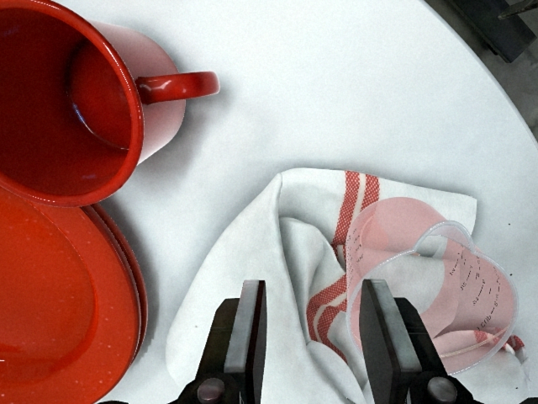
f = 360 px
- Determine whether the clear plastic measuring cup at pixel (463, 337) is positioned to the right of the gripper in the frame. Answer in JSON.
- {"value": true}
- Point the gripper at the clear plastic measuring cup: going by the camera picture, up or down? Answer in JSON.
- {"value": "down"}
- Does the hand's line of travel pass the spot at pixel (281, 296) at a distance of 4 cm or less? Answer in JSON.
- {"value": false}
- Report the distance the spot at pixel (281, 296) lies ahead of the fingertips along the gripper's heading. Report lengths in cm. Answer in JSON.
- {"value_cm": 9.0}
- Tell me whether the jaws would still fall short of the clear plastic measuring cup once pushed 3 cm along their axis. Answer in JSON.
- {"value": true}
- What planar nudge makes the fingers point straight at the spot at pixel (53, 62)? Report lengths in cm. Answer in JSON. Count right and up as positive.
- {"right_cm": -14.9, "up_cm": 7.0}
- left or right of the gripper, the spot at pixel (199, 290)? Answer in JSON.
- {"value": "left"}
